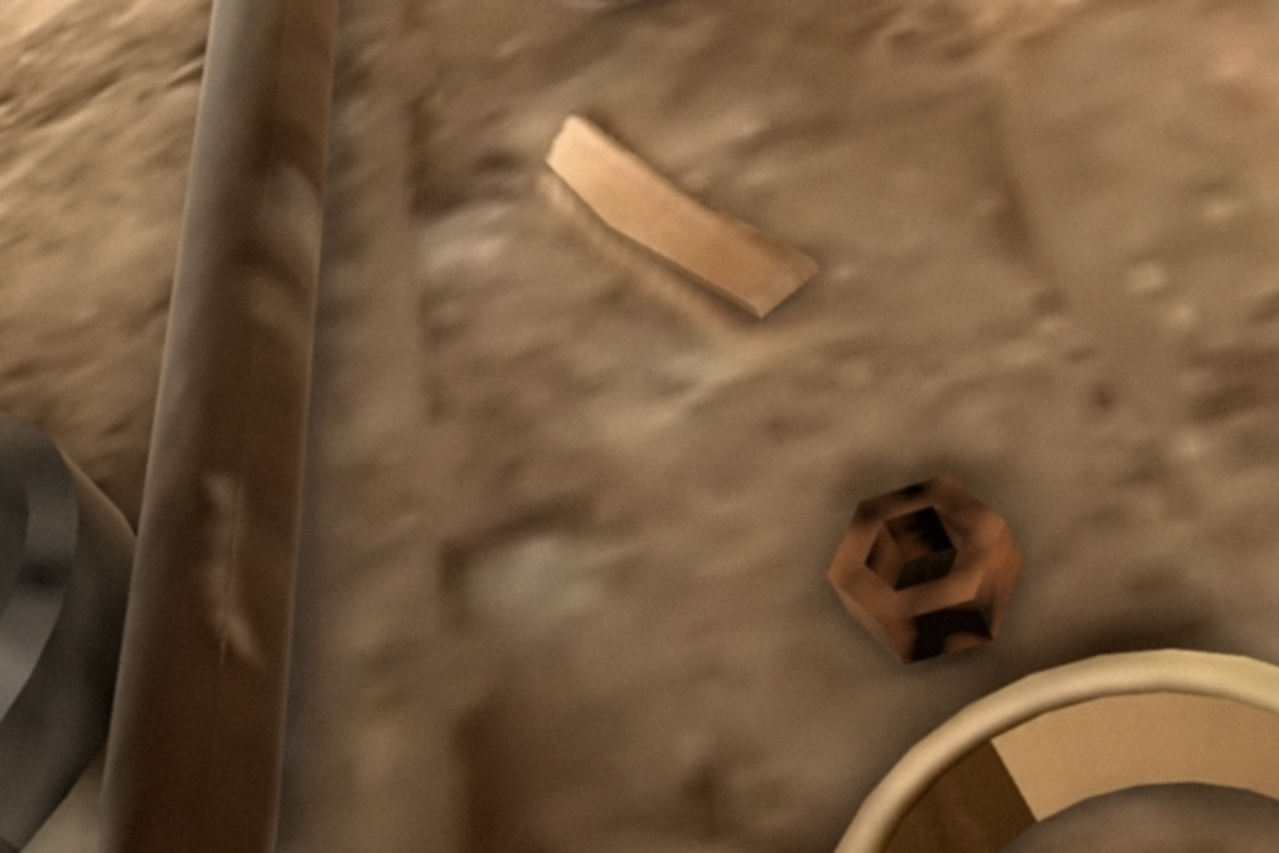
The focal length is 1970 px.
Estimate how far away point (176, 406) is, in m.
0.192
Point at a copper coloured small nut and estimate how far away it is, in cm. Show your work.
Location: (880, 556)
Opposite edges: (840, 597), (1014, 542)
Apparent size = sqrt((1014 - 840)**2 + (597 - 542)**2) = 182 px
Real size ~ 1.5 cm
Depth = focal length * real size / apparent size = 1970 * 1.5 / 182 = 16.2 cm
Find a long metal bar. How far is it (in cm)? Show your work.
Location: (218, 408)
Opposite edges: (146, 478), (302, 490)
Apparent size = sqrt((302 - 146)**2 + (490 - 478)**2) = 156 px
Real size ~ 1.5 cm
Depth = focal length * real size / apparent size = 1970 * 1.5 / 156 = 18.9 cm
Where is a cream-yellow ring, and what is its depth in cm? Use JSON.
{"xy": [934, 788], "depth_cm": 14.0}
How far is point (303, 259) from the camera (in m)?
0.212
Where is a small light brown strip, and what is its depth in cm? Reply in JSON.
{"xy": [633, 186], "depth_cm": 20.8}
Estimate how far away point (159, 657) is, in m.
0.169
